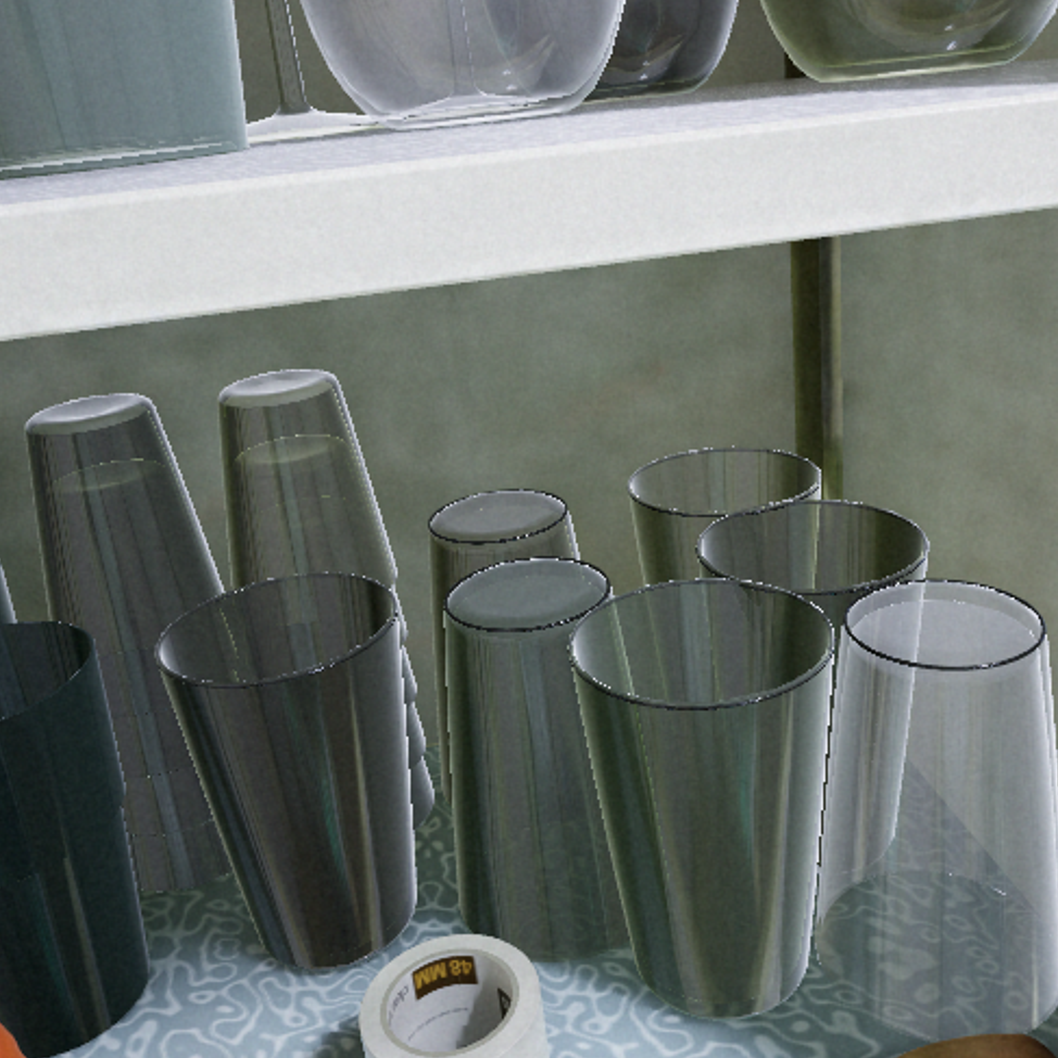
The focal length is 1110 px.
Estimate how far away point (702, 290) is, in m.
0.523
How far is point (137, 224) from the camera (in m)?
0.182
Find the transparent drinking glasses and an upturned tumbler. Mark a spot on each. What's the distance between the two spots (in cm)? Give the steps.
Transparent drinking glasses: pixel (748, 783), depth ≈ 34.0 cm
Upturned tumbler: pixel (961, 735), depth ≈ 33.9 cm
Gap across the image ≈ 6.7 cm
Depth gap = 34.0 - 33.9 = 0.1 cm
Distance = √(gap across the image² + depth gap²) = √(6.7² + 0.1²) = 6.7 cm
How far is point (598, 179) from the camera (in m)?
0.191
